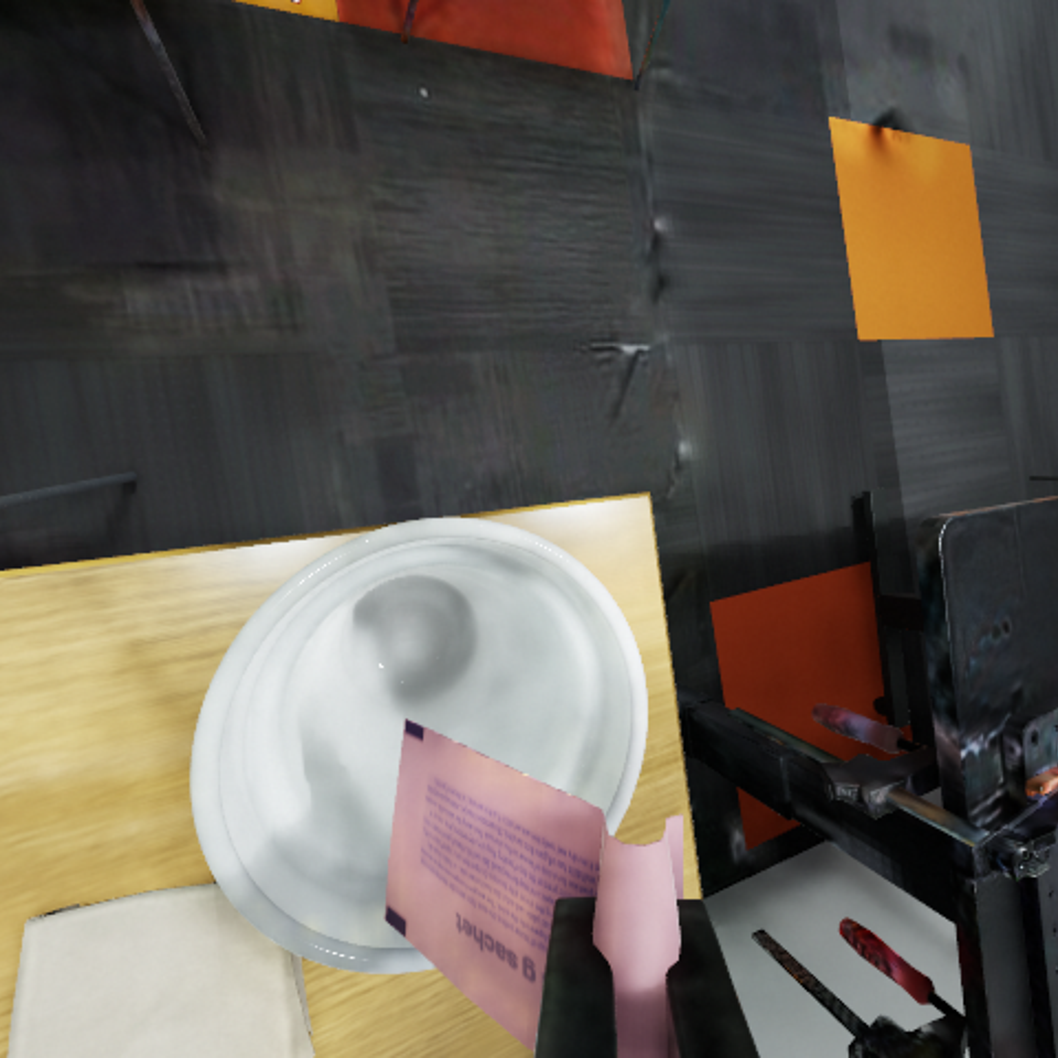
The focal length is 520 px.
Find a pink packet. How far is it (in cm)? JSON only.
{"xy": [514, 838], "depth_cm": 7.6}
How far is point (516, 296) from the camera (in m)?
1.072
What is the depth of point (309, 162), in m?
0.931
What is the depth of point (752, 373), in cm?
130.2
